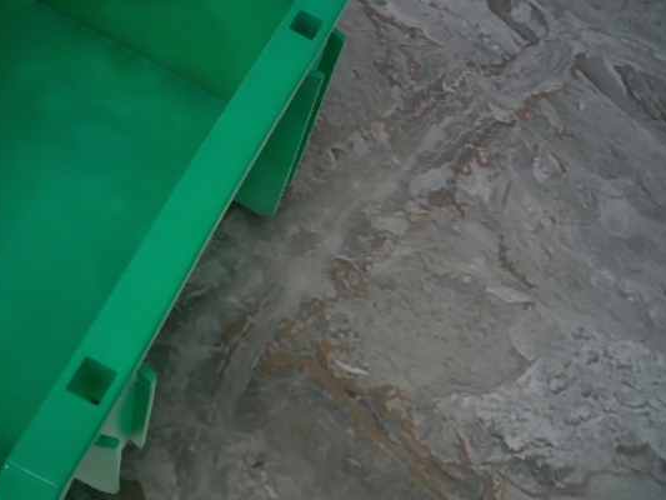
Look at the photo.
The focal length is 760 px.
Query: At what distance from the camera does the point at (364, 428) appear? No need to be exact.
Result: roughly 21 centimeters
Query: At what distance from the camera does the point at (437, 475) appear? No need to be exact.
Result: roughly 21 centimeters
Query: At what distance from the camera does the point at (168, 128) appear? No need to be exact.
Result: roughly 24 centimeters
Query: At what distance from the camera does the point at (273, 378) appear? No need to be exact.
Result: roughly 21 centimeters
Query: At what distance from the camera does the point at (579, 95) appear? No need to be exact.
Result: roughly 28 centimeters
Query: At what distance from the camera does the point at (522, 46) appear? No need to be exact.
Result: roughly 29 centimeters
Query: What's the range from the camera to the point at (40, 309)? No need to be exact.
Result: roughly 20 centimeters
